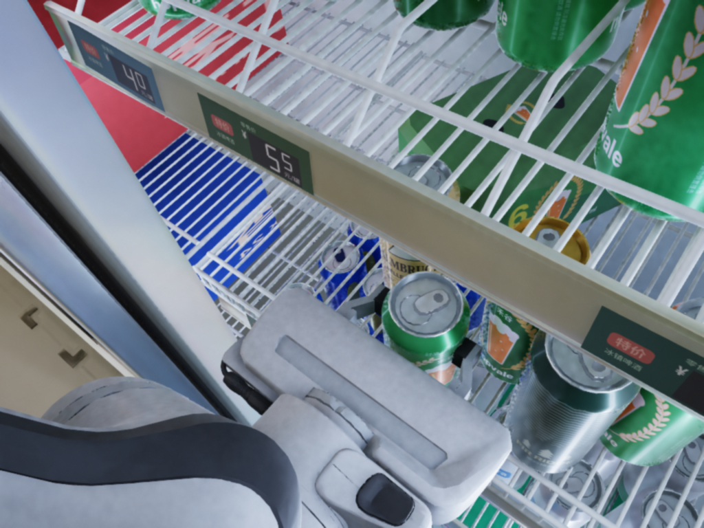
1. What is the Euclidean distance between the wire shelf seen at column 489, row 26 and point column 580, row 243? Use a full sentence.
The wire shelf seen at column 489, row 26 and point column 580, row 243 are 153mm apart.
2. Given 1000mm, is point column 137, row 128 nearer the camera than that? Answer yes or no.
Yes
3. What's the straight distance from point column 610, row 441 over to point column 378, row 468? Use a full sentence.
The straight-line distance between point column 610, row 441 and point column 378, row 468 is 212mm.
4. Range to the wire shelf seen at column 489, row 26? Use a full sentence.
Along the camera's viewing axis, the wire shelf seen at column 489, row 26 is 350mm out.
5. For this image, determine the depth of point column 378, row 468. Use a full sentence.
The scene depth at point column 378, row 468 is 332mm.
